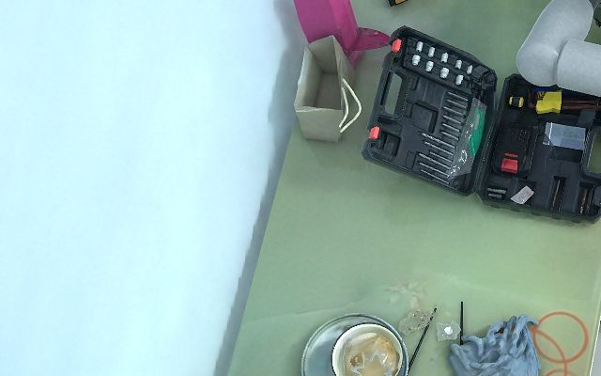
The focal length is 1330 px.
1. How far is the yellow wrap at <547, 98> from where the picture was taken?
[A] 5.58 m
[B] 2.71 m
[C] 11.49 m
[B] 2.71 m
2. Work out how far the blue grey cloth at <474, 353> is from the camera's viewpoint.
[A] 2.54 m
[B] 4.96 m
[A] 2.54 m
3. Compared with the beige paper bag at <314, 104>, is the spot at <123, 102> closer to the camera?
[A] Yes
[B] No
[A] Yes
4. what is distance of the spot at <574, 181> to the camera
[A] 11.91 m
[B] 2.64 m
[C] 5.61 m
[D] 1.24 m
[B] 2.64 m
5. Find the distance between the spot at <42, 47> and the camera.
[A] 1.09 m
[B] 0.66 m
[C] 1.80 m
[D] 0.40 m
[C] 1.80 m
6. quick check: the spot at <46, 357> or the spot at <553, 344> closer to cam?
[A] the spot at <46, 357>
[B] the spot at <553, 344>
[A] the spot at <46, 357>
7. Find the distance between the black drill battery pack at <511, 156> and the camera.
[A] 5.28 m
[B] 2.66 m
[B] 2.66 m
